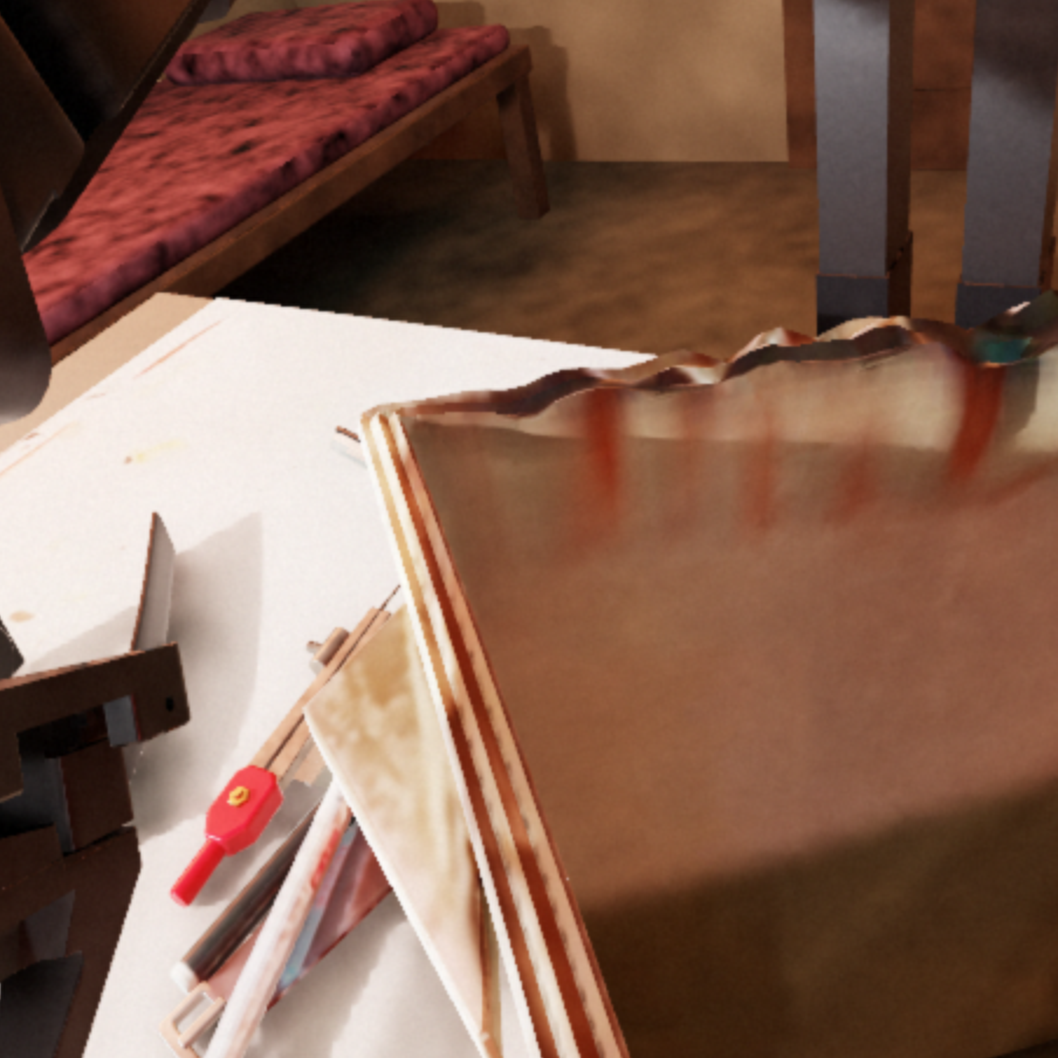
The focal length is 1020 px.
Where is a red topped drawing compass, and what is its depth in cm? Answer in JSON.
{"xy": [256, 785], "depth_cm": 26.5}
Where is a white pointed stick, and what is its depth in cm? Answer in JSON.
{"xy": [246, 1017], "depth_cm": 21.1}
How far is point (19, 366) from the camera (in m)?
0.175
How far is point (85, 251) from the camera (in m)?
1.550
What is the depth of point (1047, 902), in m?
0.161
